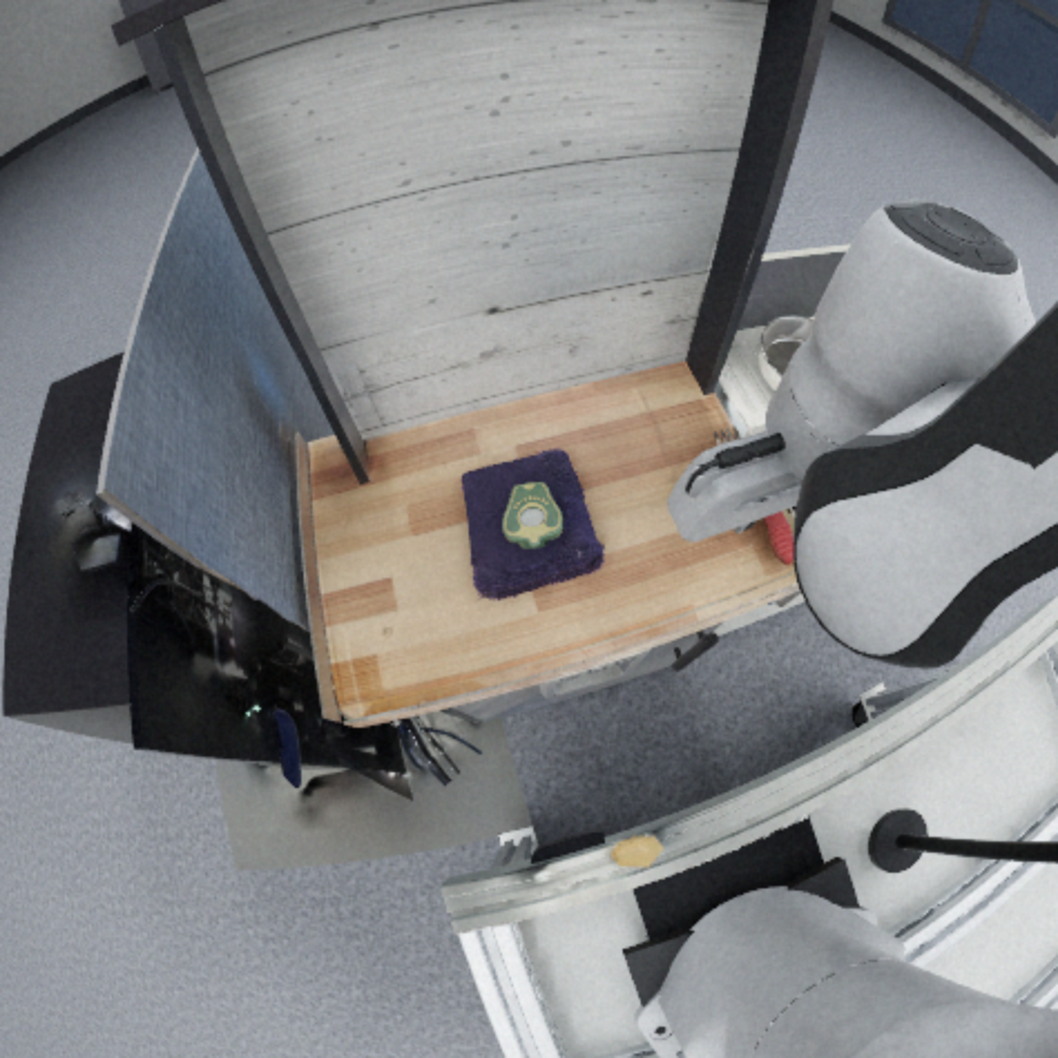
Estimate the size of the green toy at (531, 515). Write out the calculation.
Physical size ≈ 4.3 cm
Edge pixels: (505, 515), (562, 515)
Size in the image = 562 - 505 = 57 px
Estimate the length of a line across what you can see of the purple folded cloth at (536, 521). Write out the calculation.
Physical size ≈ 9.7 cm
Edge pixels: (468, 540), (587, 507)
Size in the image = √((587 - 468)² + (540 - 507)²) = 123 px
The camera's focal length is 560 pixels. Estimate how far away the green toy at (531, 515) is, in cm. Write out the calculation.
Depth = focal length · physical size / size in the image = 560 · 4.3 / 57 = 42.2 cm
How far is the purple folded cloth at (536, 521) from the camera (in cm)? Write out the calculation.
Depth = focal length · physical size / size in the image = 560 · 9.7 / 123 = 44.2 cm
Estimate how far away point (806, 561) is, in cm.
20.0
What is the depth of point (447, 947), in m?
0.632
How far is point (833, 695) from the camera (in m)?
0.816
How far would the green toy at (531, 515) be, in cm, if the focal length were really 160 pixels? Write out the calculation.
Depth = focal length · physical size / size in the image = 160 · 4.3 / 57 = 12.1 cm
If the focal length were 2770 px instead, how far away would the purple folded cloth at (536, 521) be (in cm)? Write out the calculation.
Depth = focal length · physical size / size in the image = 2770 · 9.7 / 123 = 218.4 cm
